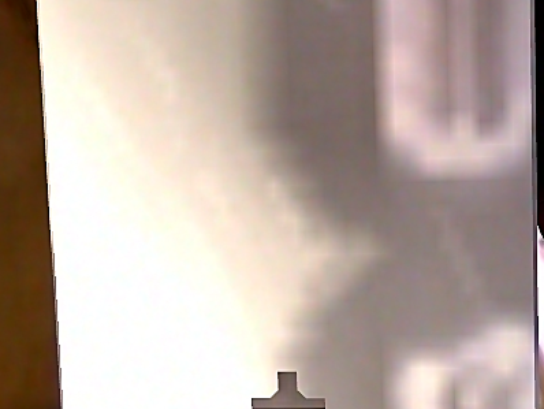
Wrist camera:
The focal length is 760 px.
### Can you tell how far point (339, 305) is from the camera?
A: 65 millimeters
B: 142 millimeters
B

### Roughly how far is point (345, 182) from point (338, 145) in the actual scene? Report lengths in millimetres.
7 millimeters

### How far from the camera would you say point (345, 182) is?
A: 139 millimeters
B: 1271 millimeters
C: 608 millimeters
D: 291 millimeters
A

